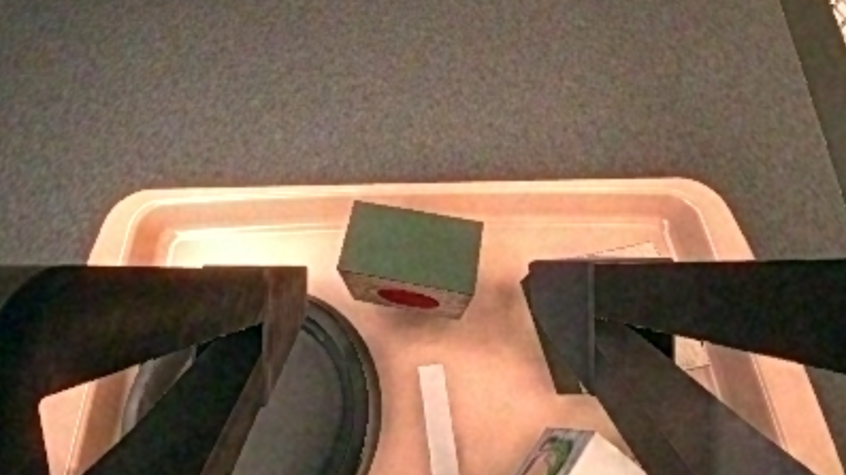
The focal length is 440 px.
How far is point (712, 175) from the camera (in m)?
0.17
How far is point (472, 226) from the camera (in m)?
0.12
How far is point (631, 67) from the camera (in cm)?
19.1
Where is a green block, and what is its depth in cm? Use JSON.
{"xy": [435, 284], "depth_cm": 11.2}
